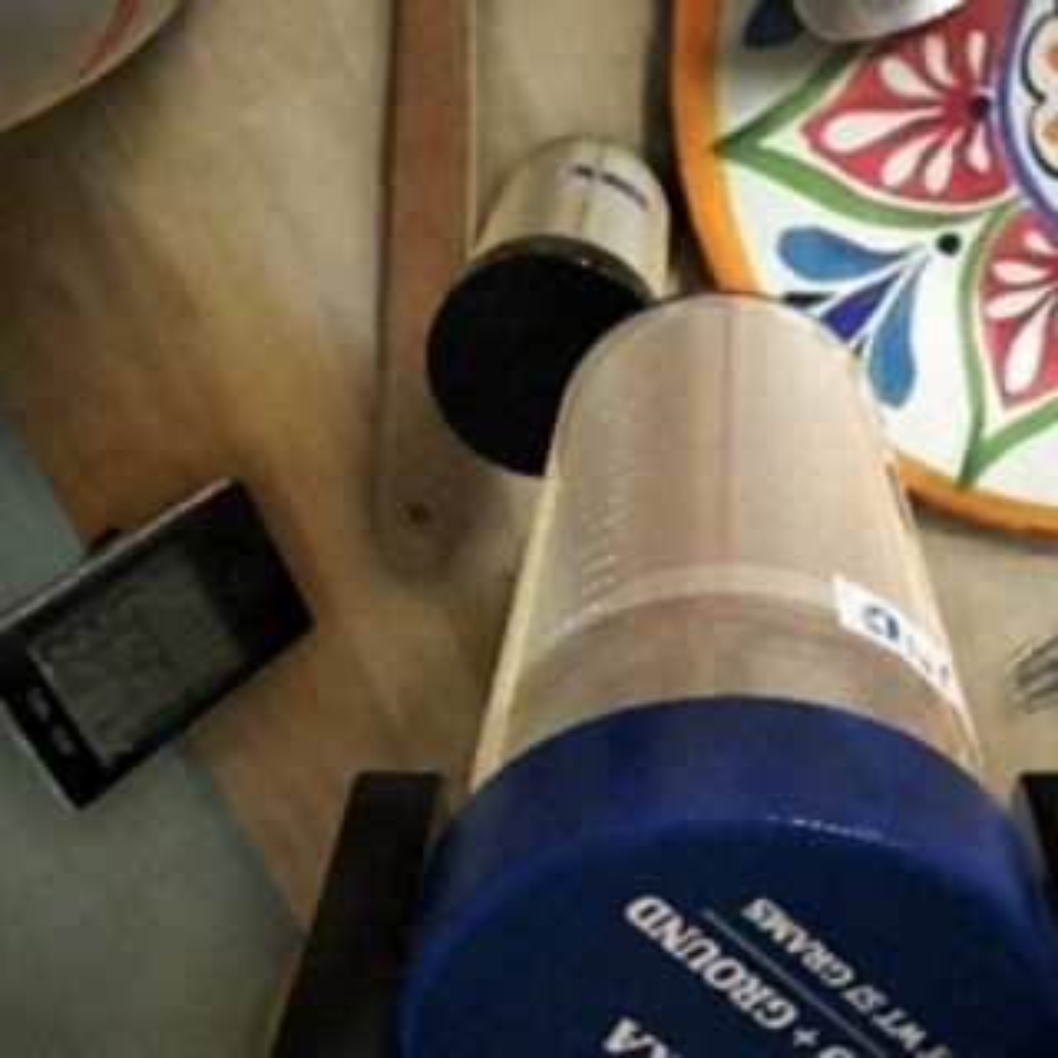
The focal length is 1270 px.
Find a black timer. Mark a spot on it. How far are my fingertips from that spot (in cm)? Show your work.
Where the fingertips would meet: at (725, 817), depth ≈ 11.5 cm
Black timer: at (160, 610), depth ≈ 37.0 cm
Ahead = object depth - fingertip depth = 37.0 - 11.5 = 25.5 cm
Right of the fingertips ≈ -15.6 cm
Down from the fingertips ≈ -0.2 cm
Distance = √(ahead² + right² + down²) = √(25.5² + (-15.6)² + (-0.2)²) = 29.9 cm
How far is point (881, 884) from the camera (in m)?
0.08
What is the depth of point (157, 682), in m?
0.37
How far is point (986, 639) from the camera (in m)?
0.42
